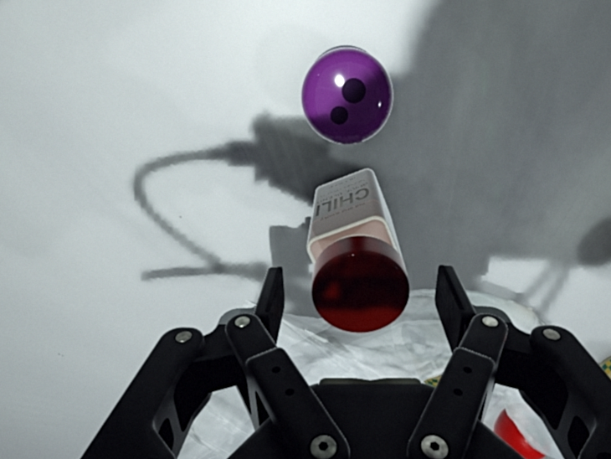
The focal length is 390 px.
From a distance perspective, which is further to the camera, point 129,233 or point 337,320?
point 129,233

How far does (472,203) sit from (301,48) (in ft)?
0.486

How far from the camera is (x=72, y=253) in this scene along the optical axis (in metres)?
0.303

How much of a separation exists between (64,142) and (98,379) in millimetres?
205

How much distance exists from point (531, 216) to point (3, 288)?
391 mm

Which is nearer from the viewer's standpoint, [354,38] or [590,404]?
[590,404]

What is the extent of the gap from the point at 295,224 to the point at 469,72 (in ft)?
0.481

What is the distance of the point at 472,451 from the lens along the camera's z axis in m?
0.093

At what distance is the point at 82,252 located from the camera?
30.2 cm

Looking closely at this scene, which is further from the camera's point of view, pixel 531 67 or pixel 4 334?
pixel 4 334

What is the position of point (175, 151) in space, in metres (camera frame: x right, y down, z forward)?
(-0.082, -0.051, 0.262)

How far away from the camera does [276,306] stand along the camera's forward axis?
0.537 ft

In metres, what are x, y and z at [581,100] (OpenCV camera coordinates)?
(0.169, -0.079, 0.225)

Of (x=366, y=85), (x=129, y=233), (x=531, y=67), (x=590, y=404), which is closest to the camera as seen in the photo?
(x=590, y=404)

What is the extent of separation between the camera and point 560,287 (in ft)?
0.926

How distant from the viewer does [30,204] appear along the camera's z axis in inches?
11.35

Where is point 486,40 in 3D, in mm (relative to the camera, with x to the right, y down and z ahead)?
(105, -109, 217)

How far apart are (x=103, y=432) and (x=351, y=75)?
15.7 centimetres

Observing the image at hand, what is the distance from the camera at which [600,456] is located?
0.289 ft

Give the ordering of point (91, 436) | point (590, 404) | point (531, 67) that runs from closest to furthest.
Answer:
point (590, 404) < point (531, 67) < point (91, 436)

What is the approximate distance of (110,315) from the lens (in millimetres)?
326

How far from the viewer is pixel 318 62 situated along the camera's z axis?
18.0 centimetres

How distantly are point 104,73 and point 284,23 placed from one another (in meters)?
0.112
